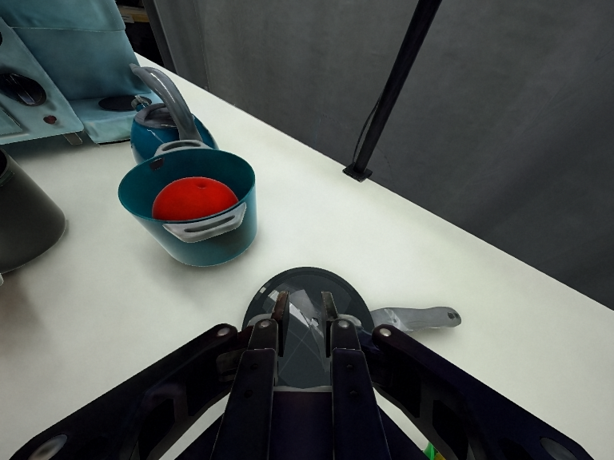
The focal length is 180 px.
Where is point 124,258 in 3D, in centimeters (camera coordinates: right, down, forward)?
(-20.1, 3.1, 20.2)

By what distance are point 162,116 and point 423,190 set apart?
84.9cm

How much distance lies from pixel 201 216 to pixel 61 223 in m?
0.187

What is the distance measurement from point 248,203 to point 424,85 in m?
0.702

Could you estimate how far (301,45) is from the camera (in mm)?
713

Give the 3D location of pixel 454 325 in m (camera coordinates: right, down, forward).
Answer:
(0.143, 0.093, 0.178)

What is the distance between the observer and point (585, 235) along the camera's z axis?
0.555 meters

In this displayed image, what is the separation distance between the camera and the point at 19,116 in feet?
0.802

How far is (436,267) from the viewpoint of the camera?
0.808 feet

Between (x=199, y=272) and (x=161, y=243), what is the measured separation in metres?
0.049

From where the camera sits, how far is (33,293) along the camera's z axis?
17.0 centimetres

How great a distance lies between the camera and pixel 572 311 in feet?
0.752

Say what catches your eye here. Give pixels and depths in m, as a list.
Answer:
- blue pot (216, 231): 0.139 m

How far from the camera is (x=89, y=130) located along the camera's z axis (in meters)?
0.302

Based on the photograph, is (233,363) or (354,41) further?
(354,41)

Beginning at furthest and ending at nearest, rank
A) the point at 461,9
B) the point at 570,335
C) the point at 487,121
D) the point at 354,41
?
the point at 354,41
the point at 487,121
the point at 461,9
the point at 570,335

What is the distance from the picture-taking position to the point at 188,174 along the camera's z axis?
222 millimetres
